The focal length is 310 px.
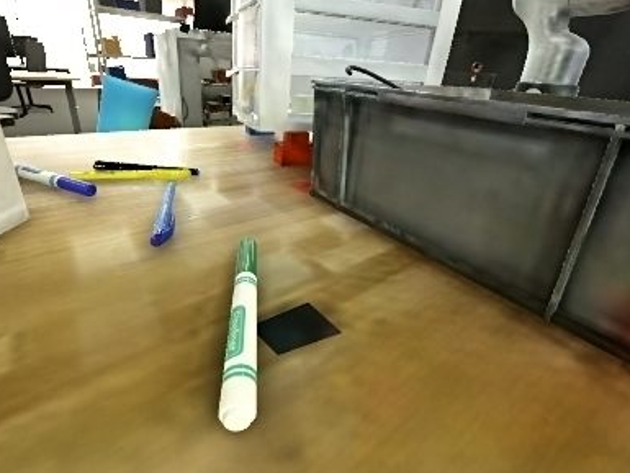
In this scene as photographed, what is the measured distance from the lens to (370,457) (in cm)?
13.3

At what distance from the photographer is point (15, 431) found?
4.82 inches

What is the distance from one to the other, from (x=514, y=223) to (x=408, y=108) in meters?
0.11

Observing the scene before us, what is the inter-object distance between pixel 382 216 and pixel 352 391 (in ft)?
0.58

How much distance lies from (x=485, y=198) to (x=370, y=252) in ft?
0.30

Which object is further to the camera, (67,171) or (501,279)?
(67,171)

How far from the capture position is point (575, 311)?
0.21 metres

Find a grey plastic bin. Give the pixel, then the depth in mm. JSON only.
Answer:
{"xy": [583, 254], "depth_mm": 195}

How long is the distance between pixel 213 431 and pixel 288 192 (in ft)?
0.92

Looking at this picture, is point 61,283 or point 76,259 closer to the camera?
point 61,283

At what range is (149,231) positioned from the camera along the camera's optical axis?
26.4cm

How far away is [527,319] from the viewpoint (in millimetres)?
215

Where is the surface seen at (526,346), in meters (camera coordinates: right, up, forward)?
(0.118, -0.059, 0.195)

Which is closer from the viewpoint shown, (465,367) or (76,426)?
(76,426)

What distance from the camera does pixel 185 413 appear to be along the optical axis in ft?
0.45

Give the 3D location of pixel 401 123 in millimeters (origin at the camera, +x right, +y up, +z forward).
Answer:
(70, 97, 255)

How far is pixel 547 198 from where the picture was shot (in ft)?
0.65

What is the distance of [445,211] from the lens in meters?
0.25
